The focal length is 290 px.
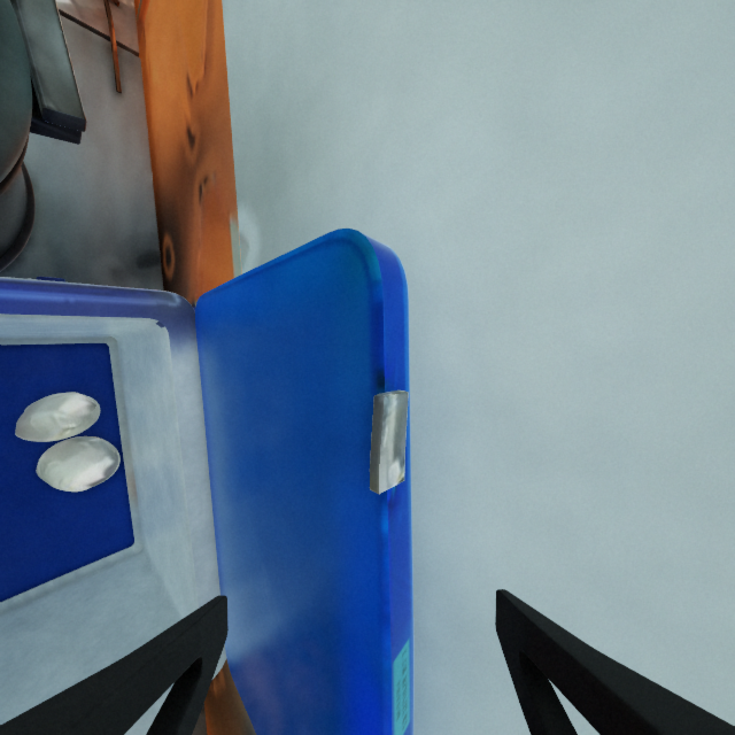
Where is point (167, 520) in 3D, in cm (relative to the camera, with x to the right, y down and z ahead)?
(-29.1, 22.2, 42.1)

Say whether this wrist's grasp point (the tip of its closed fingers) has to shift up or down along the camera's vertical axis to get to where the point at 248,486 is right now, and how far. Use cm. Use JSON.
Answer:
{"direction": "down", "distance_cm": 3.0}

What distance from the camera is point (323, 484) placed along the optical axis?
0.175 metres

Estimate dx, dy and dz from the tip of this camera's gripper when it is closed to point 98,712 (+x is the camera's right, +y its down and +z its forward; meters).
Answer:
(-0.046, -0.019, -0.044)

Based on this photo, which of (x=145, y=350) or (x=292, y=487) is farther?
(x=145, y=350)

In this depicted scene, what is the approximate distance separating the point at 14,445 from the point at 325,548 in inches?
23.80

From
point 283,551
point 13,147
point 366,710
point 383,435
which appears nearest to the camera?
point 383,435

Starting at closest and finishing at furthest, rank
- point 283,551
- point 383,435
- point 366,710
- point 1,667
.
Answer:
1. point 383,435
2. point 366,710
3. point 283,551
4. point 1,667

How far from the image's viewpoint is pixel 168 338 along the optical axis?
33.4 centimetres

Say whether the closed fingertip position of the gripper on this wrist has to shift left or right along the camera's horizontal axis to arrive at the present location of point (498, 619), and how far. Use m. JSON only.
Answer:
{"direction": "right", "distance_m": 0.044}

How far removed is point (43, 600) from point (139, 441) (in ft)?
0.945

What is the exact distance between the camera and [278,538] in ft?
0.754

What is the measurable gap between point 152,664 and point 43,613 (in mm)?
673

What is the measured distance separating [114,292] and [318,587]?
0.336 m

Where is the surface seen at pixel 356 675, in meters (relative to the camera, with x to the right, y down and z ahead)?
(-0.006, 0.177, 0.167)

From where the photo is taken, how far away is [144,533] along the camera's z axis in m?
0.560

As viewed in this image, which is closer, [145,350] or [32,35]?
[32,35]

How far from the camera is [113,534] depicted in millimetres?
553

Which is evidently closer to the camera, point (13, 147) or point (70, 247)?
point (13, 147)

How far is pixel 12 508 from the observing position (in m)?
0.462

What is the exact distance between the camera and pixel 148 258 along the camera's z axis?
60.1 cm

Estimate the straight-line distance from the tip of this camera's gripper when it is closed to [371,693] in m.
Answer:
0.116

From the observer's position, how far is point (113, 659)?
0.381 m

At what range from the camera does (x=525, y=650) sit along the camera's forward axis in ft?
0.252

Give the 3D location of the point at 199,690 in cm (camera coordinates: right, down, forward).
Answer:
(-4.6, 8.9, 7.9)

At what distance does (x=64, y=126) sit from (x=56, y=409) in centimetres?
38.1

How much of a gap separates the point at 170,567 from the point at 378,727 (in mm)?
427
